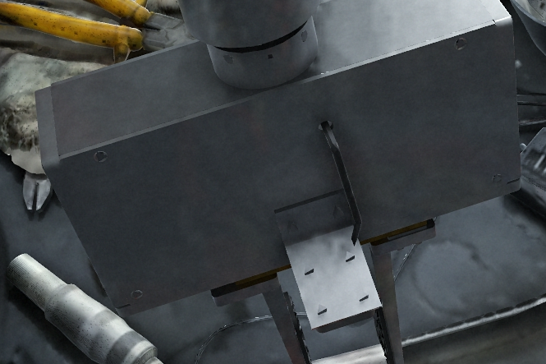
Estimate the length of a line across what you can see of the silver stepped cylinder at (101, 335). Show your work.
Real size ≈ 3.2 cm
Endpoints: (87, 355), (117, 315)
Size in the image = √((117 − 87)² + (355 − 315)²) = 50 px
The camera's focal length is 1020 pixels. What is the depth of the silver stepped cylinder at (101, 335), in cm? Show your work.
Depth = focal length × real size / size in the image = 1020 × 3.2 / 50 = 65.3 cm
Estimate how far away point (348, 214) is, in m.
0.384
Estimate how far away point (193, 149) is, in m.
0.348
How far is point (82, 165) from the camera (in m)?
0.341
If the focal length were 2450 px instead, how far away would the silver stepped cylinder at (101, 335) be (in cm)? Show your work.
Depth = focal length × real size / size in the image = 2450 × 3.2 / 50 = 156.8 cm
